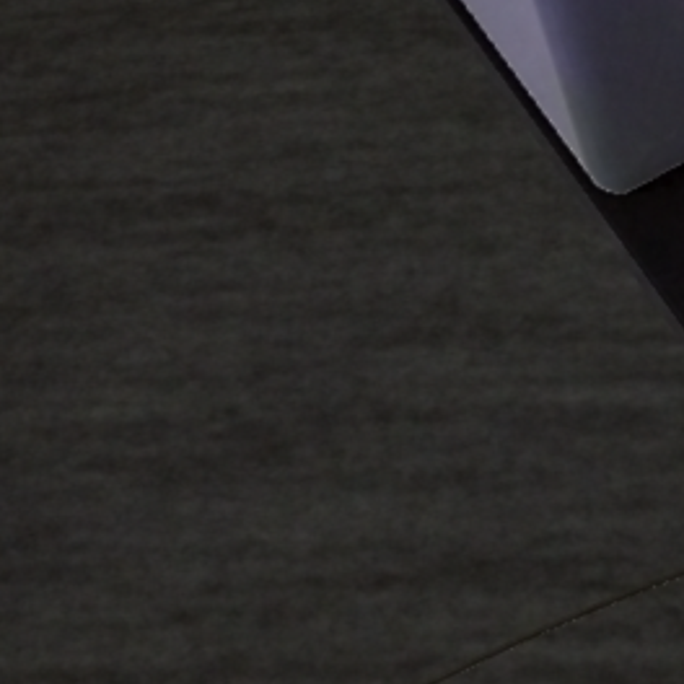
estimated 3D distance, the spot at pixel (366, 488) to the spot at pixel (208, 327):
0.19 m
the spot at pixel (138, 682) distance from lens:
2.05 m
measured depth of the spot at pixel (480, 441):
2.09 m
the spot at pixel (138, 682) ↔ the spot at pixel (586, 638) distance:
0.29 m
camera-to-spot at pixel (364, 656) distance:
2.01 m
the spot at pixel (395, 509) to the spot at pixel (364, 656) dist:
0.11 m
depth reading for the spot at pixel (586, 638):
1.98 m
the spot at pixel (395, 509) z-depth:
2.07 m
